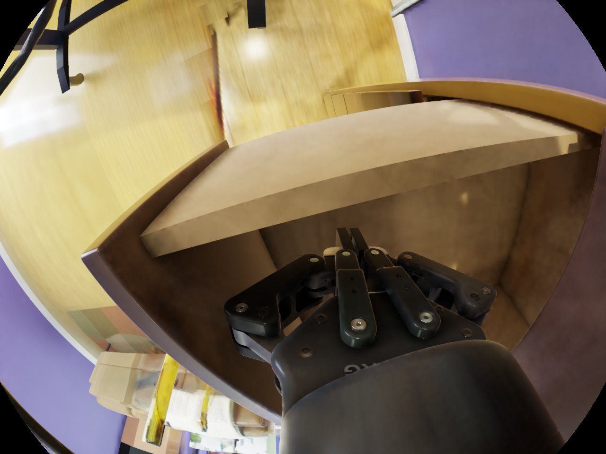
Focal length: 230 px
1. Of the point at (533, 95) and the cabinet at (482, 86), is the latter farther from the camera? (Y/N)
Y.
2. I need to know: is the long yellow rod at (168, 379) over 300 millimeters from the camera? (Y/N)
Y.
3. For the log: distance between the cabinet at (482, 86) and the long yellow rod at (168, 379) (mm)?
1101 millimeters.
